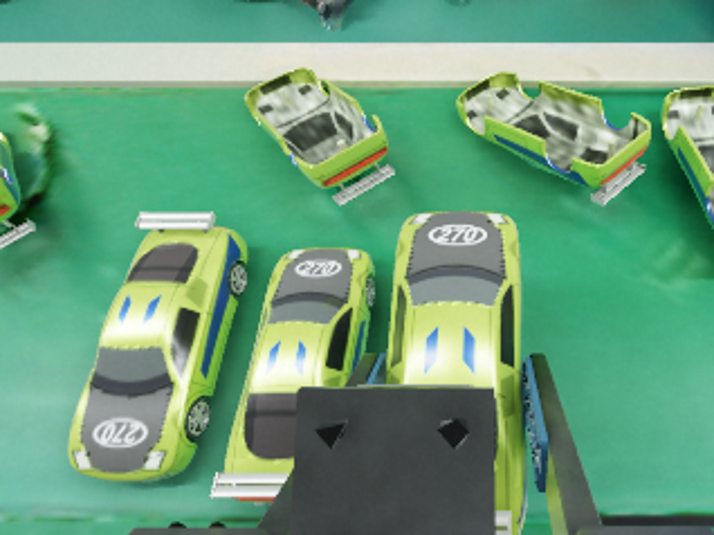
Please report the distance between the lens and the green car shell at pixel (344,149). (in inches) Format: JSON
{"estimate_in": 10.8}
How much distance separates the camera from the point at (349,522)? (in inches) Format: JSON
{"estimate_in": 2.4}
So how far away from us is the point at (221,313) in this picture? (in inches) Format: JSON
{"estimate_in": 10.9}
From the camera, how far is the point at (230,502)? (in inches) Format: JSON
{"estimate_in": 9.6}
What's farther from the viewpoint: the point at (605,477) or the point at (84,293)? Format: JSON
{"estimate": "point at (84,293)"}
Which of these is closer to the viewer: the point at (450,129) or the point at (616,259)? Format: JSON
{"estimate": "point at (616,259)"}
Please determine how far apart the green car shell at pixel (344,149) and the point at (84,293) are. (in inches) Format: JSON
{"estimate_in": 7.2}
